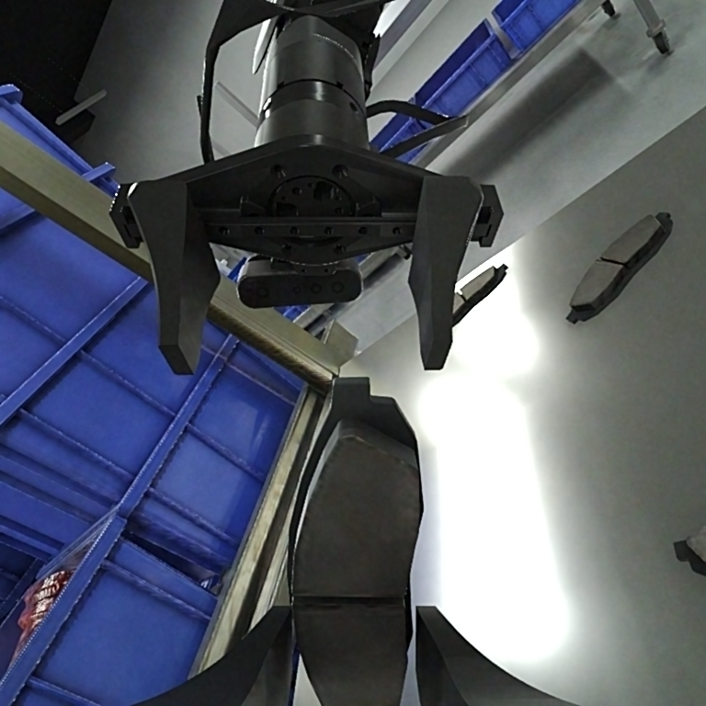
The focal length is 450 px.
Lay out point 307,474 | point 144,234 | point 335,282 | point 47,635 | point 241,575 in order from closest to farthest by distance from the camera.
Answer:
point 307,474
point 144,234
point 335,282
point 47,635
point 241,575

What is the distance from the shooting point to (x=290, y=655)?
0.135 metres

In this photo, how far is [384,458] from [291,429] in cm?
55.0

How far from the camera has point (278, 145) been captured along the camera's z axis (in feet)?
0.580

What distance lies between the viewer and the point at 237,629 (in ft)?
1.499

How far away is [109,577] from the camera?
0.461 meters

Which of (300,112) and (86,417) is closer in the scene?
(300,112)

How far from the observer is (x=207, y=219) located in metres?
0.193

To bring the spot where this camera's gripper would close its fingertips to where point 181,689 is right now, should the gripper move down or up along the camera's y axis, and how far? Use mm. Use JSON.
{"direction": "up", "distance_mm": 19}

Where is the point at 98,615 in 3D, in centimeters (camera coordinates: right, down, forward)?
(-24.7, 25.5, 43.9)

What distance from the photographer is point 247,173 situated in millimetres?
183

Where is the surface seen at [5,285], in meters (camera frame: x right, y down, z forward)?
(-0.433, -0.084, 0.563)

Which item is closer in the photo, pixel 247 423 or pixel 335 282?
pixel 335 282

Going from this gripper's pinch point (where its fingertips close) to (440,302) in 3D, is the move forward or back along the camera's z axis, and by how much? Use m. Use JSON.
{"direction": "forward", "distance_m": 0.020}

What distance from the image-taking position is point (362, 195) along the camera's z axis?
0.637ft

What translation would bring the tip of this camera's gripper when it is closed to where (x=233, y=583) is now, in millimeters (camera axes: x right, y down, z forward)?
(-127, 157, 340)

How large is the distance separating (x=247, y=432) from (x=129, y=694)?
34.3 cm

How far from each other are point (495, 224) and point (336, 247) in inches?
2.95

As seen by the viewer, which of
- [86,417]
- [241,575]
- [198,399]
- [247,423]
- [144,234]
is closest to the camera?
[144,234]

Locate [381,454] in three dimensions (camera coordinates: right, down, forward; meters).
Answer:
(0.007, 0.025, 0.110)

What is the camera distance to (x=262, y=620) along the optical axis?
4.93 inches

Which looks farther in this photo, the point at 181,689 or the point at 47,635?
the point at 47,635

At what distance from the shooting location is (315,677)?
13.3cm

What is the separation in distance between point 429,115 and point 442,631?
249 mm

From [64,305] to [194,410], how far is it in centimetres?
21.9

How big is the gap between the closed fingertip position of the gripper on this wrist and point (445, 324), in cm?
10.3

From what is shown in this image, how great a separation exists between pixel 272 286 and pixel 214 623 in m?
0.370
